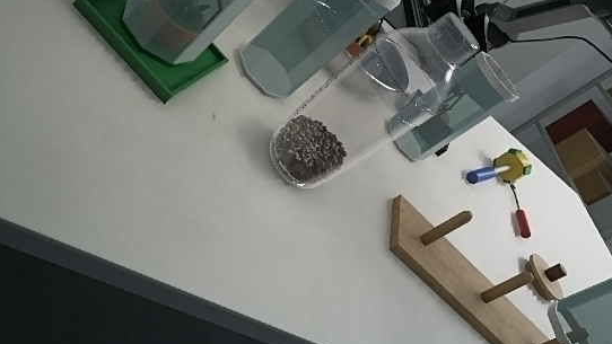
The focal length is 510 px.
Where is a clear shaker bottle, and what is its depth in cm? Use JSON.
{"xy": [344, 100], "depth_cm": 46.4}
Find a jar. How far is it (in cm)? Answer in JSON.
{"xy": [272, 65], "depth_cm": 56.7}
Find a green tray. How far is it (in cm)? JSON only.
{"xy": [99, 6], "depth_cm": 46.1}
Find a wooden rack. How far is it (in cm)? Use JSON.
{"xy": [453, 288], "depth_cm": 61.3}
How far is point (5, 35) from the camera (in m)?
0.37
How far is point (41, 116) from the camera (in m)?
0.35
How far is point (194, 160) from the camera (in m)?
0.44
